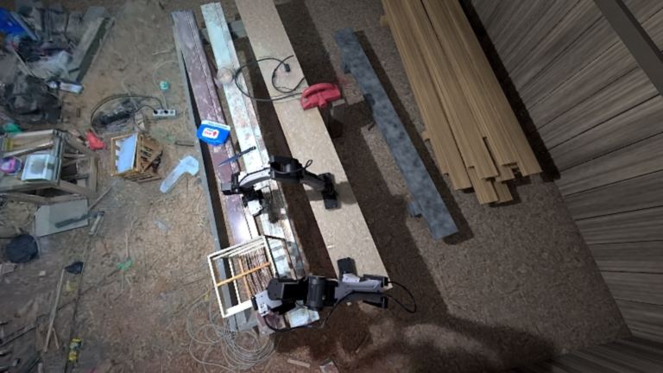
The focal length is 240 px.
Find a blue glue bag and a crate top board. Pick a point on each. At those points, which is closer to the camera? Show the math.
Blue glue bag: pixel (218, 130), depth ≈ 138.9 cm
Crate top board: pixel (122, 167), depth ≈ 170.8 cm
Compare the depths: 138.9 < 170.8
Closer: blue glue bag
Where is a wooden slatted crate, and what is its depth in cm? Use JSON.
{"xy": [142, 140], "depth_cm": 180.3}
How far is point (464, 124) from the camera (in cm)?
180.0
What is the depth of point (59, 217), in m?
1.815
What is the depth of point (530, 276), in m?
1.759
